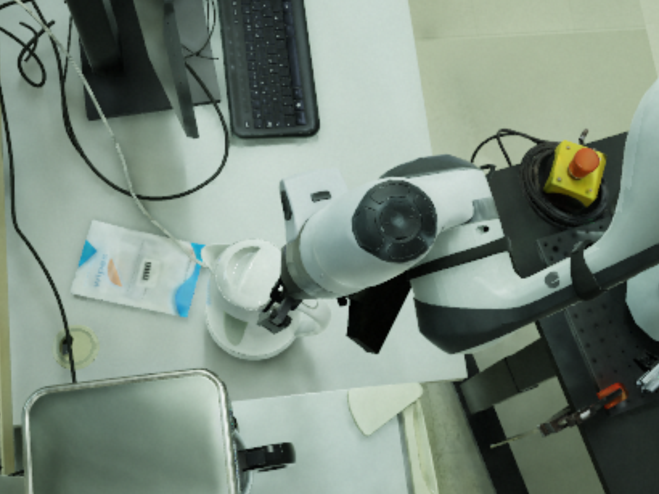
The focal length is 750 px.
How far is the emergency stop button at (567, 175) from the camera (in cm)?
119.2
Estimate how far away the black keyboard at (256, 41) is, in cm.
140.4
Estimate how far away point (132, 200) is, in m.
1.31
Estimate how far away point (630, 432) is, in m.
1.19
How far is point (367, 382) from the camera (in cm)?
127.4
